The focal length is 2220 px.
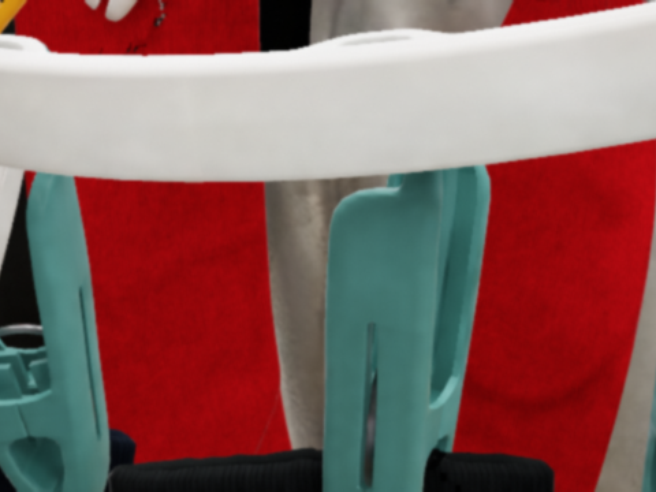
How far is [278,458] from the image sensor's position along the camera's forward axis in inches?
12.75

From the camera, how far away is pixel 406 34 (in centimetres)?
27.9

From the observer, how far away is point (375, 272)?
11.69 inches

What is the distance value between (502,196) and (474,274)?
0.323 metres

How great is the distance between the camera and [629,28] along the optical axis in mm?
268

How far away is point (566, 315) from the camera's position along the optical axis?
0.646 m

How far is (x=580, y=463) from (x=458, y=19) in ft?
0.472

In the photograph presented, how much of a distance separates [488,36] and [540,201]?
36.9 centimetres

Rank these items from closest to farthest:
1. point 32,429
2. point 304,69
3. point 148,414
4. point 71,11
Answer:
point 304,69, point 32,429, point 71,11, point 148,414

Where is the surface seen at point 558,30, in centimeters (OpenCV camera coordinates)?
(2.8, -2.6, 26.9)

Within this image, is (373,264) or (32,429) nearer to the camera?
(373,264)

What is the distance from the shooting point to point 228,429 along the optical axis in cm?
63.2

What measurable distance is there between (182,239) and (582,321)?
124 mm

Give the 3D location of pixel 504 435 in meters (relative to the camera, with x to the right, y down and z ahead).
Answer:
(0.053, 0.057, 0.667)

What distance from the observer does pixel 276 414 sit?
2.117 feet

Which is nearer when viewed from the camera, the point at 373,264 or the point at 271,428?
the point at 373,264

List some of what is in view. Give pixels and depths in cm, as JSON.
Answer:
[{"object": "white oval clip hanger", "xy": [356, 107], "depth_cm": 27.6}]

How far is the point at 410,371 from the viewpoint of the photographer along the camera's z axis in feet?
0.991
